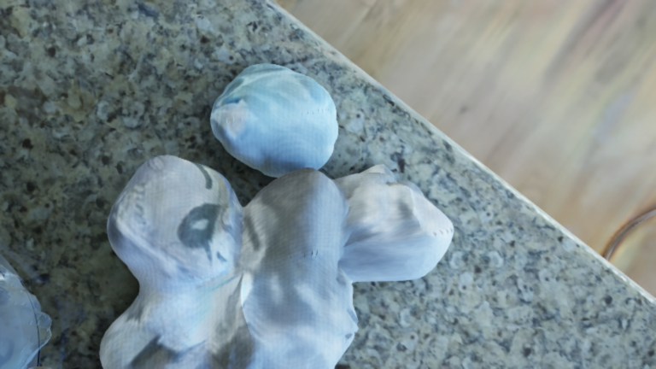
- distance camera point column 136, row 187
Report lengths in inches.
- That's 32.6 inches.
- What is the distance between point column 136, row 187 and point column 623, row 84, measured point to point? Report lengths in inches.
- About 49.3 inches.
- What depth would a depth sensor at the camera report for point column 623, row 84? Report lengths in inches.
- Maybe 75.0 inches.
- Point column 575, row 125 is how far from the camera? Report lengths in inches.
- I'd say 74.1 inches.
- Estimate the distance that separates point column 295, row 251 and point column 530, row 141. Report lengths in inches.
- My estimate is 42.8 inches.
